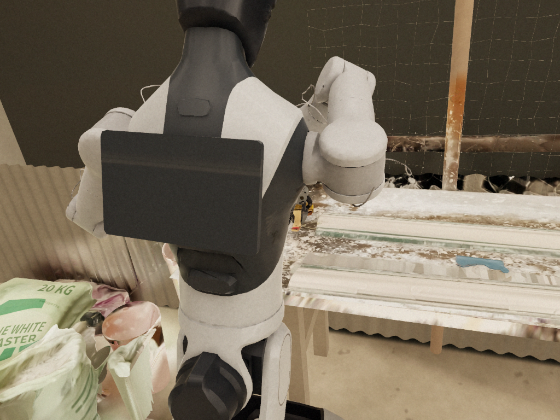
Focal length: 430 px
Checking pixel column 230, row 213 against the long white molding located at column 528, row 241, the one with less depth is pixel column 230, row 213.
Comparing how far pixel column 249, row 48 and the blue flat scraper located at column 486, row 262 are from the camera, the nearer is pixel column 249, row 48.
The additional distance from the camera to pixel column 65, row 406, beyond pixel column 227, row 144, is 74 centimetres.
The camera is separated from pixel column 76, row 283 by 191 centimetres.
